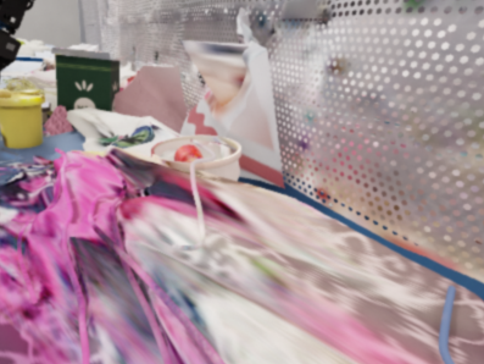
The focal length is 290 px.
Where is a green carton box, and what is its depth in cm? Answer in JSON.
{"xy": [76, 81], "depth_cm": 58.1}
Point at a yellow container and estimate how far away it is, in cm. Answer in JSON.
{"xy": [14, 127], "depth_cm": 46.0}
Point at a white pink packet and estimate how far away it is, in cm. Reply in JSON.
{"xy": [231, 75], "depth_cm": 43.6}
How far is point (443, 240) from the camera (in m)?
0.292
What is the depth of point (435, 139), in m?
0.281
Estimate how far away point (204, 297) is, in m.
0.179
